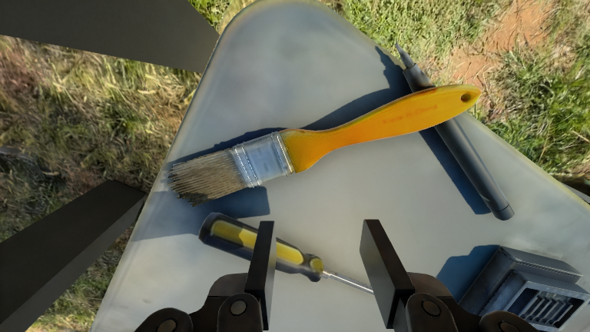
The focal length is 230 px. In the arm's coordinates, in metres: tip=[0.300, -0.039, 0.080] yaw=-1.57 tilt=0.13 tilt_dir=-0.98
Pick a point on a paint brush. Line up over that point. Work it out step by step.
Paint brush: pixel (263, 157)
Where the gripper would land: (305, 196)
Error right in the picture ~ -0.026 m
Error up in the picture ~ 0.032 m
Picture right, in the arm's axes = (cos(yaw), sin(yaw)) = (cos(-1.57), sin(-1.57)) = (0.001, -1.000)
Picture up, in the arm's axes = (-sin(yaw), cos(yaw)) = (1.000, 0.001)
Move = error right * picture right + error up * picture up = -0.026 * (0.001, -1.000) + 0.032 * (1.000, 0.001) = (0.032, 0.026) m
New position = tip + move = (0.300, -0.039) + (0.032, 0.026) = (0.332, -0.013) m
Length of the move = sqrt(0.032**2 + 0.026**2) = 0.041 m
Lined up already (within 0.02 m)? 0.041 >= 0.02, so no
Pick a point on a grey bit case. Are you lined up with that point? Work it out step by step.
Grey bit case: pixel (483, 289)
Where the gripper would land: (305, 196)
Error right in the picture ~ 0.141 m
Error up in the picture ~ -0.082 m
Picture right, in the arm's axes = (cos(yaw), sin(yaw)) = (cos(-1.57), sin(-1.57)) = (0.001, -1.000)
Picture up, in the arm's axes = (-sin(yaw), cos(yaw)) = (1.000, 0.001)
Move = error right * picture right + error up * picture up = 0.141 * (0.001, -1.000) + (-0.082) * (1.000, 0.001) = (-0.082, -0.141) m
New position = tip + move = (0.300, -0.039) + (-0.082, -0.141) = (0.218, -0.180) m
Length of the move = sqrt((-0.082)**2 + (-0.141)**2) = 0.163 m
Lined up (within 0.02 m)? 0.163 >= 0.02, so no
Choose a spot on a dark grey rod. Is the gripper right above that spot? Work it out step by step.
Dark grey rod: pixel (472, 159)
Where the gripper would land: (305, 196)
Error right in the picture ~ 0.101 m
Error up in the picture ~ 0.027 m
Picture right, in the arm's axes = (cos(yaw), sin(yaw)) = (cos(-1.57), sin(-1.57)) = (0.001, -1.000)
Picture up, in the arm's axes = (-sin(yaw), cos(yaw)) = (1.000, 0.001)
Move = error right * picture right + error up * picture up = 0.101 * (0.001, -1.000) + 0.027 * (1.000, 0.001) = (0.027, -0.101) m
New position = tip + move = (0.300, -0.039) + (0.027, -0.101) = (0.327, -0.140) m
Length of the move = sqrt(0.027**2 + (-0.101)**2) = 0.105 m
Lined up (within 0.02 m)? 0.105 >= 0.02, so no
